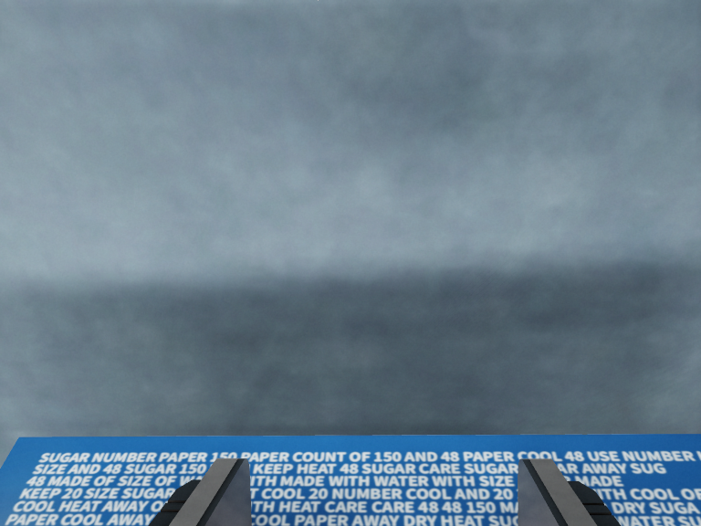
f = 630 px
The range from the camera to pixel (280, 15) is 0.160 m.
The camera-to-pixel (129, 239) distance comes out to 0.198 m.
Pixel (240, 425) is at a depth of 0.246 m.
